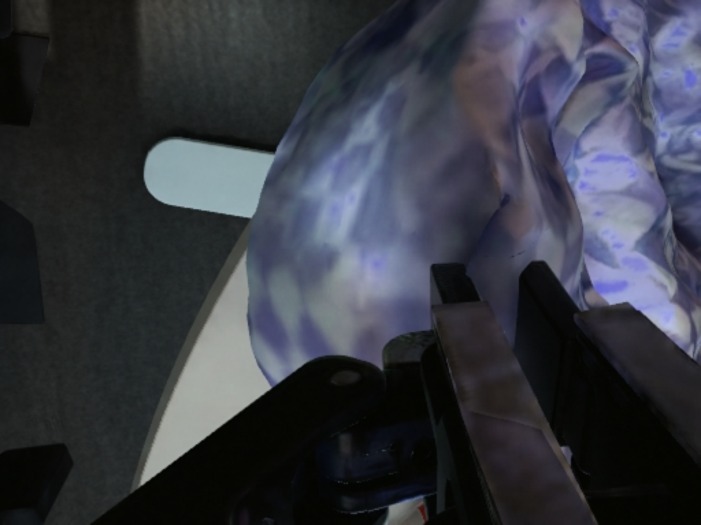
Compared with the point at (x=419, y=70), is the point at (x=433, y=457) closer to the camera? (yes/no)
Yes
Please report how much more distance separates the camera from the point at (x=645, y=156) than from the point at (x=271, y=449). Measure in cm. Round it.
by 15 cm
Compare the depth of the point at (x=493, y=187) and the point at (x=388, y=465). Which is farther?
I think the point at (x=493, y=187).
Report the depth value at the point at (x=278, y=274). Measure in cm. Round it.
It's about 22 cm away.
